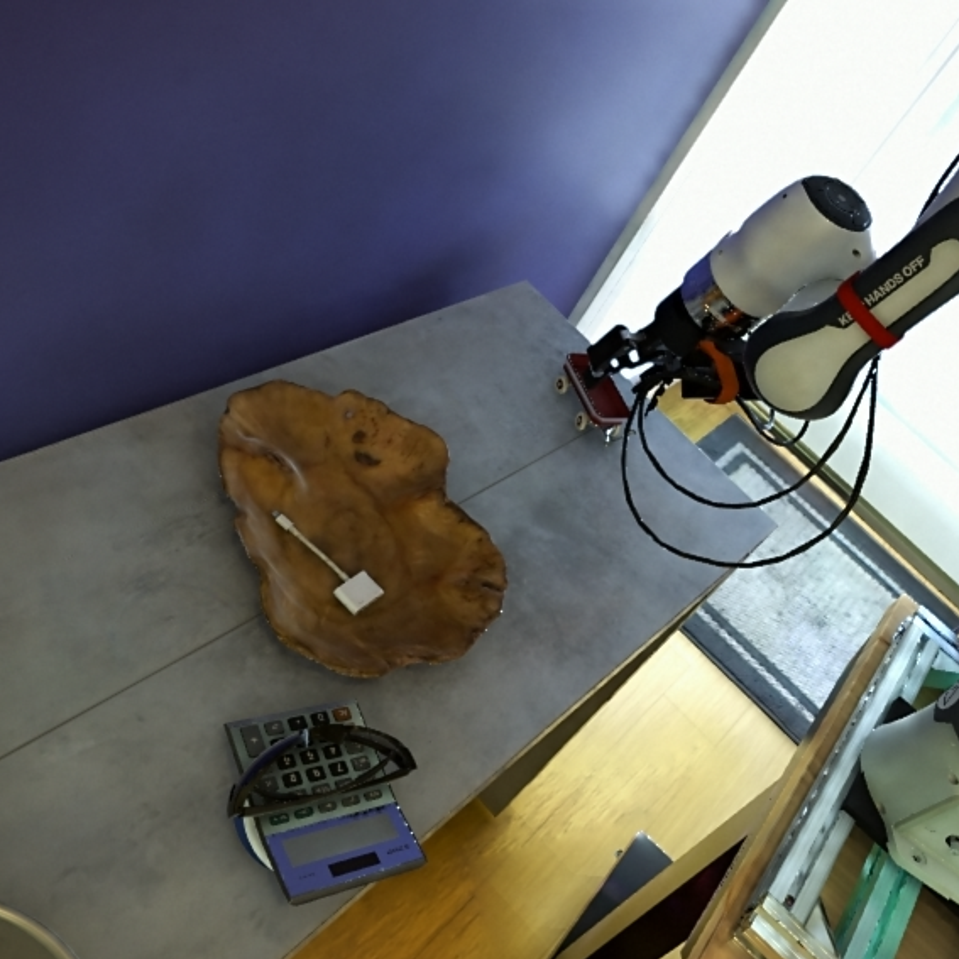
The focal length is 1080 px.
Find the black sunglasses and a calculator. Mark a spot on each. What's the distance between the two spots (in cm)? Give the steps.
Black sunglasses: at (349, 733), depth ≈ 75.9 cm
Calculator: at (350, 858), depth ≈ 72.9 cm
Gap across the image ≈ 7.8 cm
Depth gap = 75.9 − 72.9 = 3.0 cm
Straight-line distance = √(gap across the image² + depth gap²) = √(7.8² + 3.0²) = 8.4 cm
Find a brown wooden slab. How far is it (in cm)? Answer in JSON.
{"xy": [276, 450], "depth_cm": 96.3}
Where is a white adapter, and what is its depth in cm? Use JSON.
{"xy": [357, 601], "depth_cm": 91.0}
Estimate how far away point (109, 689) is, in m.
0.79
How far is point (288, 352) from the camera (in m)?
1.13
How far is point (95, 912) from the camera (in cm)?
68.9
